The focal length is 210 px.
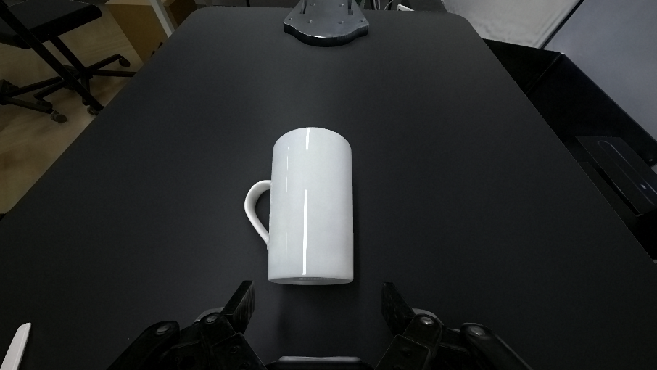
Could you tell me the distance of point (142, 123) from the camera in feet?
0.999

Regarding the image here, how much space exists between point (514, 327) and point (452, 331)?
0.492ft

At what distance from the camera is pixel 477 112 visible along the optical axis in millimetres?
362

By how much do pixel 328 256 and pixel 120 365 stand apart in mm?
111

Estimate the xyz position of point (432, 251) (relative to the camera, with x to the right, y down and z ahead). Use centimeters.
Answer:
(10.4, 6.9, 23.0)

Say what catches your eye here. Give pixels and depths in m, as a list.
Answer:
- metal mounting plate [331, 7]: 0.529 m
- white mug [299, 159]: 0.182 m
- white spoon [20, 342]: 0.155 m

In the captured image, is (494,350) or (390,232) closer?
(494,350)

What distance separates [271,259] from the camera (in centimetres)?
16.0

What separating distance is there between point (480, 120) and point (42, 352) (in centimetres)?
55.6

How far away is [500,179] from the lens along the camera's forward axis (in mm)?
288

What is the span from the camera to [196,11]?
53.3 cm

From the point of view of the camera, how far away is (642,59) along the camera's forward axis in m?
0.597

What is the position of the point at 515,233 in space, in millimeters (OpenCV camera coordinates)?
(198, 52, 248)

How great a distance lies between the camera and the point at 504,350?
0.086 m

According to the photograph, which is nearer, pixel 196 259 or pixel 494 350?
pixel 494 350

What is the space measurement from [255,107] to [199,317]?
1.015 ft

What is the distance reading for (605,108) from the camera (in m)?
0.629
